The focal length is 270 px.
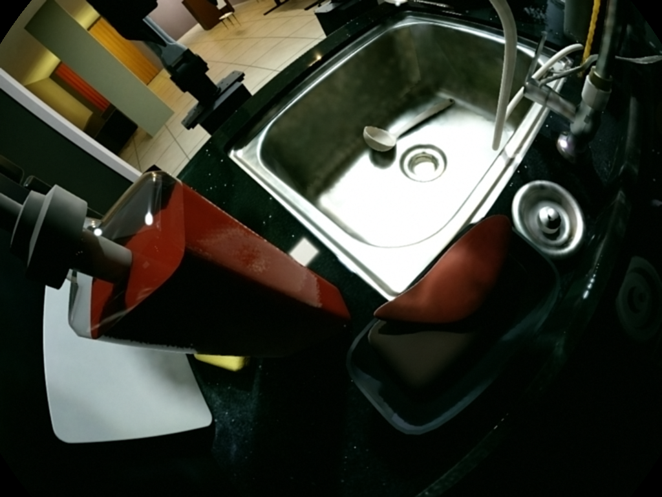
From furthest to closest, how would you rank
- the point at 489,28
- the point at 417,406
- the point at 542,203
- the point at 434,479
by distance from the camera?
the point at 489,28 > the point at 542,203 > the point at 417,406 > the point at 434,479

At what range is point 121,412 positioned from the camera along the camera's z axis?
0.585 ft

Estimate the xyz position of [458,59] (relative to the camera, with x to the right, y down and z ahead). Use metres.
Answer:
(0.297, -0.440, 0.466)

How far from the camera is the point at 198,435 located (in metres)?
0.26

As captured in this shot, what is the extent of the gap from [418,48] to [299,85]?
0.33 meters

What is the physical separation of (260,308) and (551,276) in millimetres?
175

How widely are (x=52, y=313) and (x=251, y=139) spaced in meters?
0.43

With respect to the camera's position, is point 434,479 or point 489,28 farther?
point 489,28

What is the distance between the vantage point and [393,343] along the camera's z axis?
127mm

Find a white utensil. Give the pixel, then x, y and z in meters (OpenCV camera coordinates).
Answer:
(375,137), at (0.104, -0.259, 0.585)

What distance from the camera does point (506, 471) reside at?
88 mm

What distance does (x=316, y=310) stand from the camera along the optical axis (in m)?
0.17

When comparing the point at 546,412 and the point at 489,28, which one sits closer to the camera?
the point at 546,412

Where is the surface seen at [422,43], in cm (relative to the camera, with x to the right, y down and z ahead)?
(22.1, -49.5, 49.0)

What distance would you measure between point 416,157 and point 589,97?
1.454 ft

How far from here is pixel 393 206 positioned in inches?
20.64

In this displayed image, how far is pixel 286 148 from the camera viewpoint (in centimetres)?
50.9

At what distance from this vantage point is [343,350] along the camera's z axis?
24.0 cm
